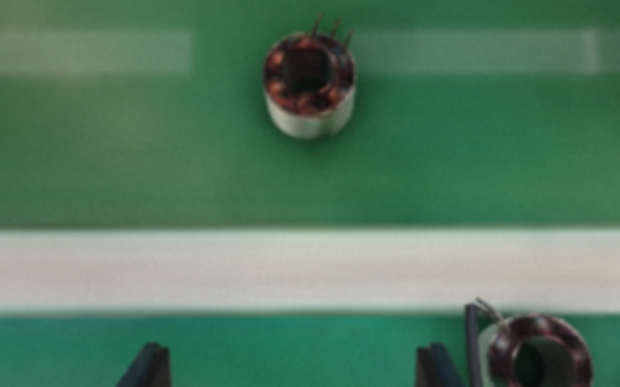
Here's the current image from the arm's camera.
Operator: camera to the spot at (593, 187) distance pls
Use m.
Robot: 0.316 metres
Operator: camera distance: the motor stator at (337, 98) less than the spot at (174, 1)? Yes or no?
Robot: Yes
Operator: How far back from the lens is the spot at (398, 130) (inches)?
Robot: 12.9 inches
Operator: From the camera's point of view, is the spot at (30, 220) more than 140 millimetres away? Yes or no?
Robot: Yes
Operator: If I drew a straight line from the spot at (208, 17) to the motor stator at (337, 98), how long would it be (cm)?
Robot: 10.0 centimetres
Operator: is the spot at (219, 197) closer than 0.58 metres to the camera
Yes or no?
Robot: Yes
